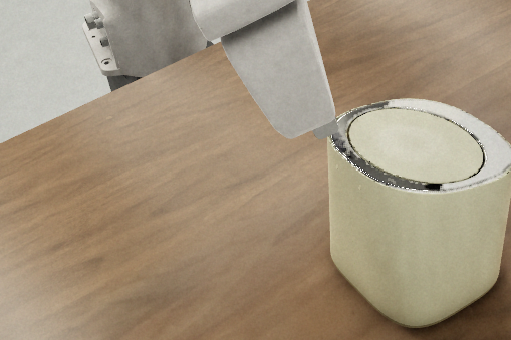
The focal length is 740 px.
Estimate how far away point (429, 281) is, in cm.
57.6
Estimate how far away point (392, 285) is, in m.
0.59
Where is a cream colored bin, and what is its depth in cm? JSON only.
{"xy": [436, 184], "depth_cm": 51.8}
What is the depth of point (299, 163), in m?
0.78
